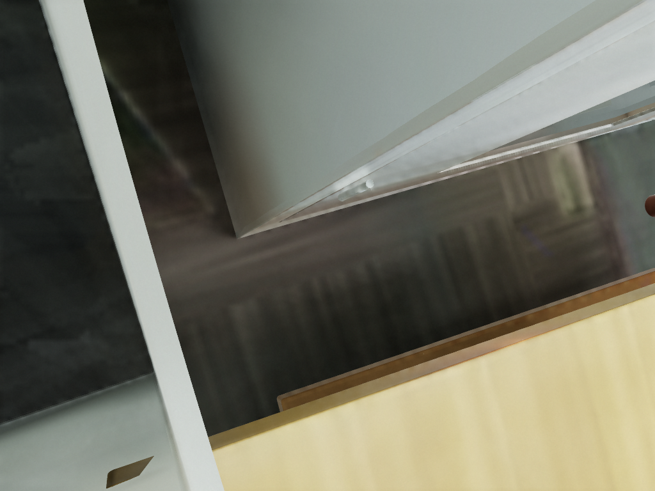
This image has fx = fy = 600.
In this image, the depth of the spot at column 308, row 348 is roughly 61.9 cm.
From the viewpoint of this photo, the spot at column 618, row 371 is 30.8 cm away.
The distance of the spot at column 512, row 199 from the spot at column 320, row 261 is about 24.8 cm.
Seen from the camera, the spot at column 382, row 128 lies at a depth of 25.4 cm.
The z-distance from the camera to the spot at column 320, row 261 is 63.2 cm.
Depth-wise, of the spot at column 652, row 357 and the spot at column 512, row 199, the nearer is the spot at column 652, row 357.
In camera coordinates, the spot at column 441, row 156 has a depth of 36.2 cm.
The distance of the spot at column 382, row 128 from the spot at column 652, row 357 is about 19.2 cm.
